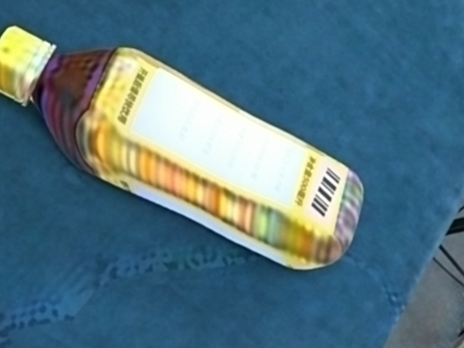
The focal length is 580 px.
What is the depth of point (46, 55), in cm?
28.6
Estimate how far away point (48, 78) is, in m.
0.287
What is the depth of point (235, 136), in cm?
30.7
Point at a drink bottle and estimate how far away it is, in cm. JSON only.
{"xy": [110, 122], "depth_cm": 27.9}
